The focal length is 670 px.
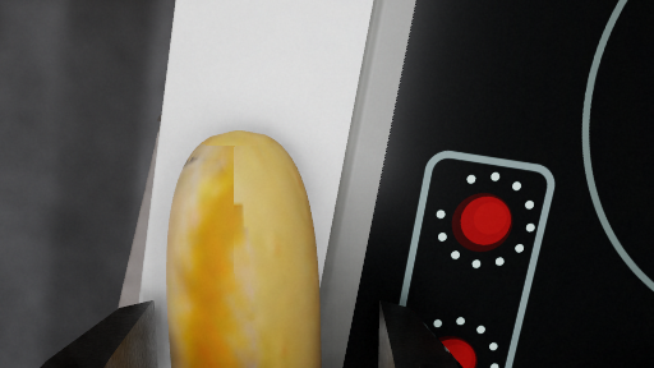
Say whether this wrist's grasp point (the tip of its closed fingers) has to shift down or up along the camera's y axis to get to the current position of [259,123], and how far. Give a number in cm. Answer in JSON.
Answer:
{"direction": "up", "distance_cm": 5.6}

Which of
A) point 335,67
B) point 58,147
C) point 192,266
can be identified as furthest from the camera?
point 58,147

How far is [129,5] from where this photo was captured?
0.662 metres

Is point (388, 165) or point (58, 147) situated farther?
point (58, 147)

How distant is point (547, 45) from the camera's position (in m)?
0.162

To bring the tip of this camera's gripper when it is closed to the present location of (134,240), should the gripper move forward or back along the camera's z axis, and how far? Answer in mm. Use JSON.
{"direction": "forward", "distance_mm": 138}

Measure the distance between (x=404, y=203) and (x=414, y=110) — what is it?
24 millimetres

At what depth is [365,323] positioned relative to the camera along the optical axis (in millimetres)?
177

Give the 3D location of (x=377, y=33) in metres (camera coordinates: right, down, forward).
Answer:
(0.012, -0.036, 0.161)

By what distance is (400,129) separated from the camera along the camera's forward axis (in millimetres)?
166

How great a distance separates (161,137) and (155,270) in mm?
35

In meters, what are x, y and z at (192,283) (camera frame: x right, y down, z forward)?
(-0.029, 0.021, 0.145)

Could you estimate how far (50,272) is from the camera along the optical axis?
72.3 centimetres

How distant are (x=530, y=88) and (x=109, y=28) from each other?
1.916 ft

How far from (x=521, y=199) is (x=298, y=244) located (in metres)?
0.061

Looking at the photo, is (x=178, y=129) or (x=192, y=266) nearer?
(x=192, y=266)

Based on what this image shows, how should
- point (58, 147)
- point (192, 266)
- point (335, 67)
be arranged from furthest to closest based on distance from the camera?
point (58, 147), point (335, 67), point (192, 266)

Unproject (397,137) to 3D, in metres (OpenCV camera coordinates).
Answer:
(0.018, -0.012, 0.166)

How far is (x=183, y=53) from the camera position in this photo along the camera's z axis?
0.164 meters

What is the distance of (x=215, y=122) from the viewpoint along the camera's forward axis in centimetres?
16.8

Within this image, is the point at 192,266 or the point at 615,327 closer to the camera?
the point at 192,266

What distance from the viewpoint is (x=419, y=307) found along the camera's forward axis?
0.176m

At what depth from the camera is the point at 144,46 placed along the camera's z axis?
2.203 feet

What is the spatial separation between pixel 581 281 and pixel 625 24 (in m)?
0.065

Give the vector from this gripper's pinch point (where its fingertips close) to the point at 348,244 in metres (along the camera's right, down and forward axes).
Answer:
(0.020, -0.025, 0.005)

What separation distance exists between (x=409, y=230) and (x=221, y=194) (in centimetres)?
5.3

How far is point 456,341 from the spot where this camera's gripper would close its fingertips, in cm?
5.0
